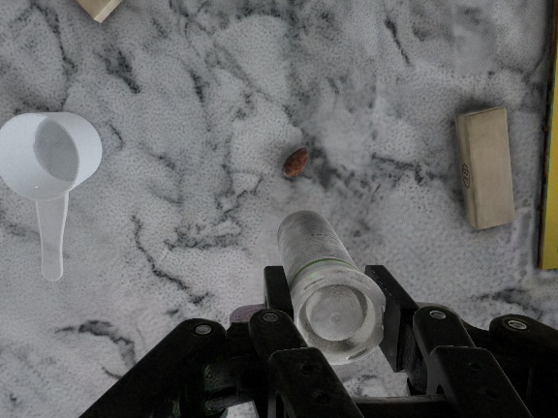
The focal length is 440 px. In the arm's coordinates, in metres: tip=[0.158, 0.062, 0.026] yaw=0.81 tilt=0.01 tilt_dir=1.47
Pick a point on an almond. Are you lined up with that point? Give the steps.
Almond: at (297, 162)
Where the gripper would land: (298, 238)
Gap right in the image ≈ 0.008 m
Gap up in the image ≈ 0.029 m
Image right, in the arm's axes = (cos(yaw), sin(yaw)) = (cos(0.81), sin(0.81)) = (0.689, 0.724)
Image up, in the arm's axes = (-sin(yaw), cos(yaw)) = (-0.724, 0.689)
Move = gap right · image right + gap up · image up = 0.008 · (0.689, 0.724) + 0.029 · (-0.724, 0.689) = (-0.015, 0.026) m
Goal = tip + move = (0.158, 0.062) + (-0.015, 0.026) = (0.143, 0.088) m
Length of the move = √((-0.015)² + 0.026²) = 0.030 m
Lined up (within 0.02 m)? 0.030 ≥ 0.02, so no
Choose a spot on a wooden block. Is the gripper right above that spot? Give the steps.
Wooden block: at (484, 207)
Where the gripper would land: (298, 238)
Gap right in the image ≈ 0.129 m
Gap up in the image ≈ -0.002 m
Image right, in the arm's axes = (cos(yaw), sin(yaw)) = (cos(0.81), sin(0.81)) = (0.689, 0.724)
Image up, in the arm's axes = (-sin(yaw), cos(yaw)) = (-0.724, 0.689)
Move = gap right · image right + gap up · image up = 0.129 · (0.689, 0.724) + (-0.002) · (-0.724, 0.689) = (0.090, 0.092) m
Goal = tip + move = (0.158, 0.062) + (0.090, 0.092) = (0.248, 0.154) m
Length of the move = √(0.090² + 0.092²) = 0.129 m
Lined up (within 0.02 m)? 0.129 ≥ 0.02, so no
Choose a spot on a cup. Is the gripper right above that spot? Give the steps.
Cup: at (51, 177)
Where the gripper would land: (298, 238)
Gap right in the image ≈ -0.151 m
Gap up in the image ≈ 0.021 m
Image right, in the arm's axes = (cos(yaw), sin(yaw)) = (cos(0.81), sin(0.81)) = (0.689, 0.724)
Image up, in the arm's axes = (-sin(yaw), cos(yaw)) = (-0.724, 0.689)
Move = gap right · image right + gap up · image up = -0.151 · (0.689, 0.724) + 0.021 · (-0.724, 0.689) = (-0.119, -0.095) m
Goal = tip + move = (0.158, 0.062) + (-0.119, -0.095) = (0.039, -0.033) m
Length of the move = √((-0.119)² + (-0.095)²) = 0.152 m
Lined up (within 0.02 m)? 0.152 ≥ 0.02, so no
